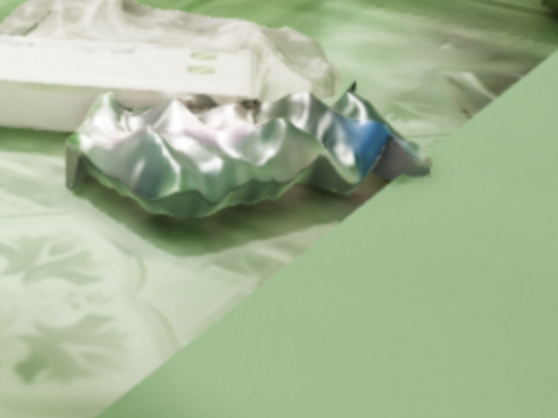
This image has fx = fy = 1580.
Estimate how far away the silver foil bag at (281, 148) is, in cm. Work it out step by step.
Physical span ≈ 17.0 cm
Opposite edges: (66, 159), (415, 142)
Apparent span = √((415 - 66)² + (159 - 142)²) = 349 px
Distance from the camera = focal length × physical span / apparent span = 1580 × 17.0 / 349 = 77.0 cm
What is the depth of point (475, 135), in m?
0.80
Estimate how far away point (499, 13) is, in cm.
99.9
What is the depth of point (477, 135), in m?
0.80
